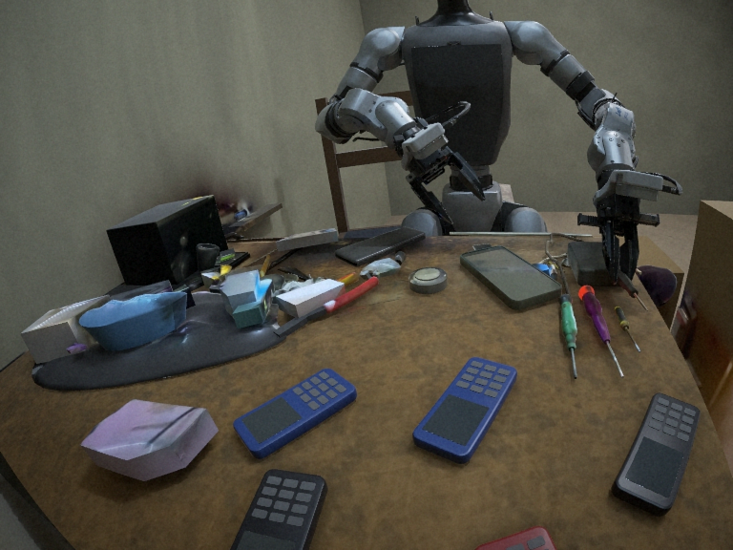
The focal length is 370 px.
Tell me how far it is between the spot at pixel [92, 481] and the spot at pixel [177, 368]. Use inches.
About 6.9 in.

Tell me how far it is between the spot at pixel [337, 254] and the spot at pixel [63, 221]. Use inches.
About 25.9 in.

Tell me how far it is between the spot at pixel [155, 485] and the spot at pixel [369, 302]. Use inches.
About 13.4 in.

Could you estimate how far the spot at pixel [369, 302] is from the camera, in inches?
About 19.2 in.

Is the spot at pixel [155, 485] less than 4.3 in away from where the picture was taken? Return a boolean.
False

Tell me the distance from the viewpoint to the spot at pixel [92, 481]. Use inches.
About 9.4 in.

camera to the spot at pixel [337, 254] distance pls
Use inches.
About 25.0 in.

